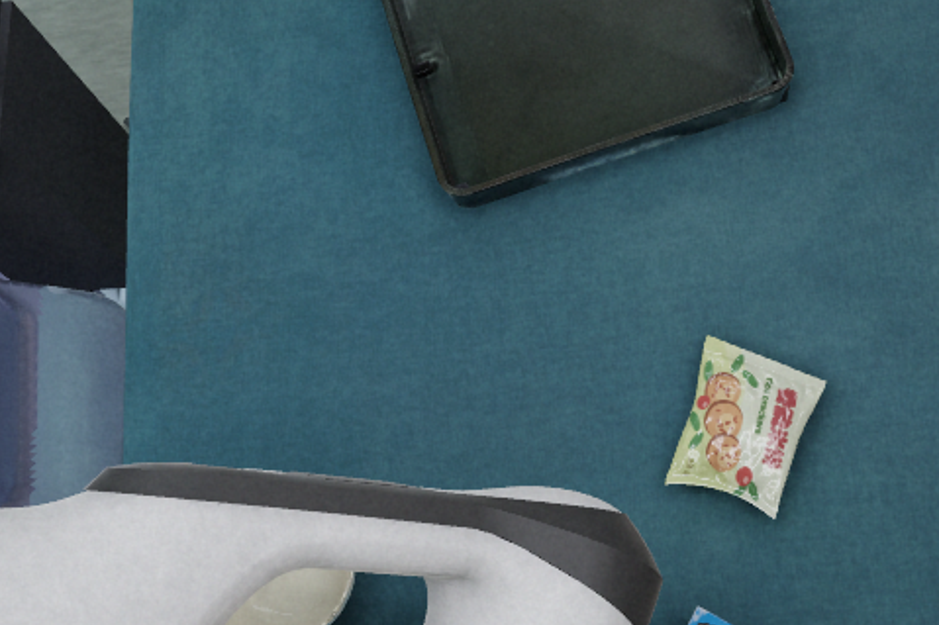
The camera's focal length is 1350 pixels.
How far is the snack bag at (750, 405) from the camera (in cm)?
98.8
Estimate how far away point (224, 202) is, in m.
1.10
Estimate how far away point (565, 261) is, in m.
1.04
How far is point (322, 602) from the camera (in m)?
0.99
